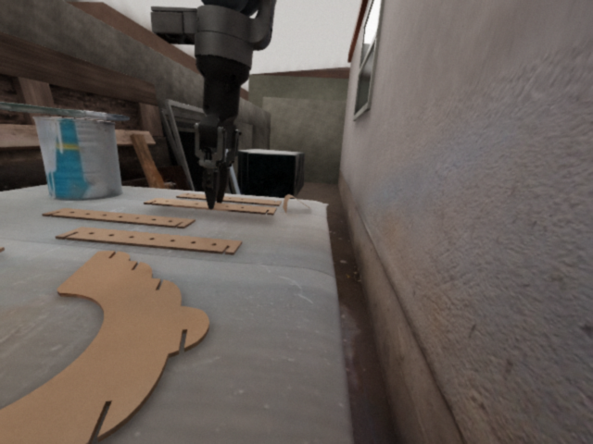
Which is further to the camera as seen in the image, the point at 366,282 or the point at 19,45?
the point at 366,282

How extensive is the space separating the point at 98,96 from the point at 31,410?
1.47 meters

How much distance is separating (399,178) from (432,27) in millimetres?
474

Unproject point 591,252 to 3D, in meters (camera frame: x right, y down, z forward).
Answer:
(0.311, 0.033, 0.277)

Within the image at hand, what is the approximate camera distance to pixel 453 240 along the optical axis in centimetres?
56.1

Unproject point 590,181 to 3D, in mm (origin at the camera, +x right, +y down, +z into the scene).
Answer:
(319, -44, 285)

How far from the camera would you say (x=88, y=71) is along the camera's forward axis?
3.636 feet

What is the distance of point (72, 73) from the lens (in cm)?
103.9

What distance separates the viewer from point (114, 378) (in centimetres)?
12.9

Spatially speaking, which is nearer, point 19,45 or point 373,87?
point 19,45

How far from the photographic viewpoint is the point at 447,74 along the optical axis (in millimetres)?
663

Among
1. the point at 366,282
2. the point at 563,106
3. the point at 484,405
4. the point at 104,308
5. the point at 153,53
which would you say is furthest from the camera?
the point at 153,53

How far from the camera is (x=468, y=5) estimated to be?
1.939 feet

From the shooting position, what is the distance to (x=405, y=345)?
30.86 inches

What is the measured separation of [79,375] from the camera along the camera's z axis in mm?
130

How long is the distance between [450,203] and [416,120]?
41.4 centimetres

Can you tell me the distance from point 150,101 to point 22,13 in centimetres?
59.0

